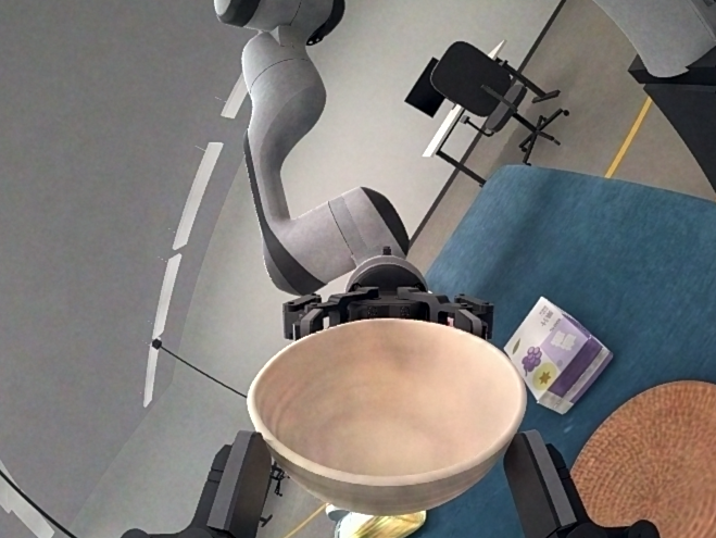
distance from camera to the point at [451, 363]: 17.3cm
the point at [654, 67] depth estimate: 21.7cm
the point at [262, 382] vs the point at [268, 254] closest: The point at [262, 382]
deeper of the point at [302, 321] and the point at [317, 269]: The point at [317, 269]
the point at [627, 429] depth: 14.8cm
